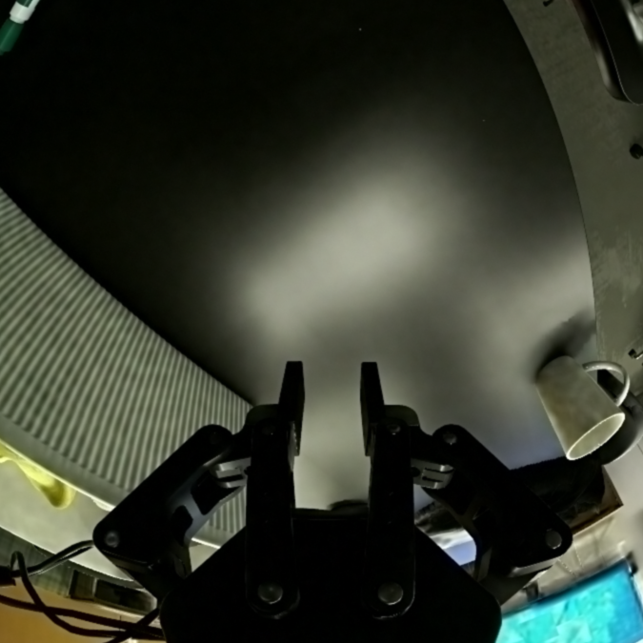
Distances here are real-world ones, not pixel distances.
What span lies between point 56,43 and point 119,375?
0.24m

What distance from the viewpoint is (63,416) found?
0.15 m

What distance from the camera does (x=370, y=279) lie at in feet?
0.87

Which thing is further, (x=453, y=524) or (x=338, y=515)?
(x=453, y=524)

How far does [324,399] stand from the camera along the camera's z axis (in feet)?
1.15

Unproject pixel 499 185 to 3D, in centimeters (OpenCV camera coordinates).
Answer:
(13.3, -10.2, 22.1)

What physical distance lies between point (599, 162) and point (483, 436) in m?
1.13

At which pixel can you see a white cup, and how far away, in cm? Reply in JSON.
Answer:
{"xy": [587, 411], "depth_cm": 27.4}

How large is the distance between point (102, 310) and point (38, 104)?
16.7cm

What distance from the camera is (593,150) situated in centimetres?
82.8

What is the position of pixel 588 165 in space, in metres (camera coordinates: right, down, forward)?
(0.931, -0.547, 0.862)

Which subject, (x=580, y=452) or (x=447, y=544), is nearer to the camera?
(x=580, y=452)

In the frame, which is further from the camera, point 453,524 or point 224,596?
point 453,524

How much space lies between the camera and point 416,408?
14.74 inches

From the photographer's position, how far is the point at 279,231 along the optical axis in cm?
23.5

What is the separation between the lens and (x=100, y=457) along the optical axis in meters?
0.16

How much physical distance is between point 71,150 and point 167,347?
0.586ft

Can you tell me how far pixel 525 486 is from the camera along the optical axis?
82mm
